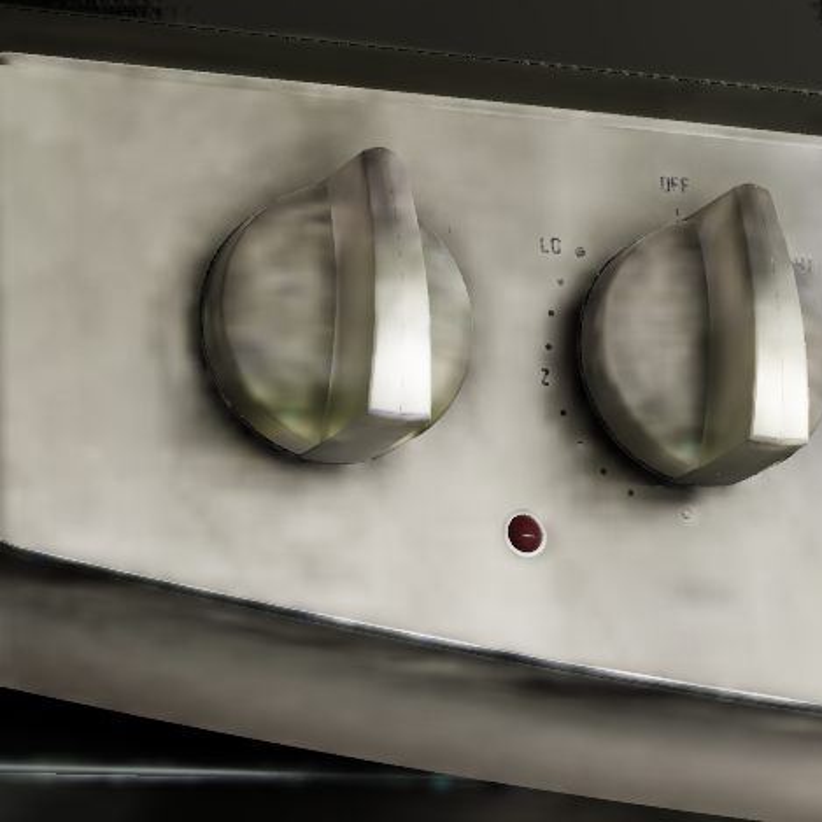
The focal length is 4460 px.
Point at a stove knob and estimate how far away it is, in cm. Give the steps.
Location: (742, 354)
Edge pixels: (653, 233), (761, 471)
Apparent span = sqrt((761 - 653)^2 + (471 - 233)^2) = 261 px
True span ≈ 5.1 cm
Distance = focal length * true span / apparent span = 4460 * 5.1 / 261 = 87.1 cm
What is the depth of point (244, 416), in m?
0.823
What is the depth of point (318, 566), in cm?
82.8
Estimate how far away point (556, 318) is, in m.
0.866
